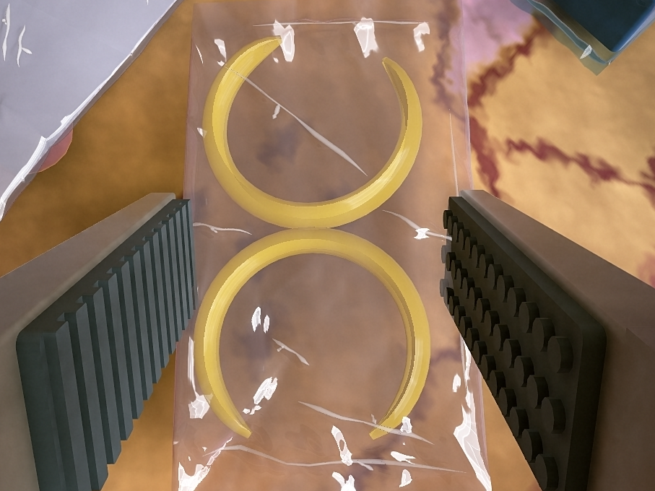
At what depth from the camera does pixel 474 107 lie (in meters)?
0.120

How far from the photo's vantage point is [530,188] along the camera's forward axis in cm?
11.6

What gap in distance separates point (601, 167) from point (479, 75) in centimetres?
3.0

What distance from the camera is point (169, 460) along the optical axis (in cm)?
11.0

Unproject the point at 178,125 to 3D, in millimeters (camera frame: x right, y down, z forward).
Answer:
(-30, -24, 121)

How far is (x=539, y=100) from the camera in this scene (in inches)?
4.75

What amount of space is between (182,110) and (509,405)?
87 mm

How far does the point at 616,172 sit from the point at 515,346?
69mm

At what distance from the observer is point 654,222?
11.4cm

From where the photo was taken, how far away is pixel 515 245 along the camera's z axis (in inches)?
2.83

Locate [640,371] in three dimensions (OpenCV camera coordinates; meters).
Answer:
(0.023, 0.009, 0.044)

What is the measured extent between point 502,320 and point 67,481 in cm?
4.9

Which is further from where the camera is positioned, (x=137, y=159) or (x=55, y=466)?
(x=137, y=159)

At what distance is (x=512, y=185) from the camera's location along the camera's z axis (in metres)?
0.116

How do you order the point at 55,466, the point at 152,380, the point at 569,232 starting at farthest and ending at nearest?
the point at 569,232
the point at 152,380
the point at 55,466

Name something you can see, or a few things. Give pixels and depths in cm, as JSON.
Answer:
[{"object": "yellow hoop earrings", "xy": [326, 378], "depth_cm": 9.6}]

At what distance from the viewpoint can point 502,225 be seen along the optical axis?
0.078 metres

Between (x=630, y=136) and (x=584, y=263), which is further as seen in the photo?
(x=630, y=136)
